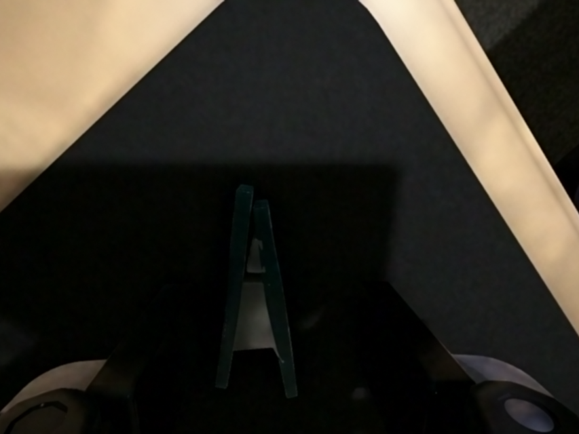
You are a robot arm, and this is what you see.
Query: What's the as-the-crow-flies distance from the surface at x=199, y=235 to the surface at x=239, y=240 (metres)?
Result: approx 0.016 metres
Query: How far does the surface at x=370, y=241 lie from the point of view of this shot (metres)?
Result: Depth: 0.089 metres.
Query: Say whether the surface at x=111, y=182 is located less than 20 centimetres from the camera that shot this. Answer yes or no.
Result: Yes
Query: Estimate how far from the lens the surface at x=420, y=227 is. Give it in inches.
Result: Around 3.5 inches.
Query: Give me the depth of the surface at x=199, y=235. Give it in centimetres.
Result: Its depth is about 8.5 centimetres.
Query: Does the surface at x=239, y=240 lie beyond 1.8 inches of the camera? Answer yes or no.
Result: Yes
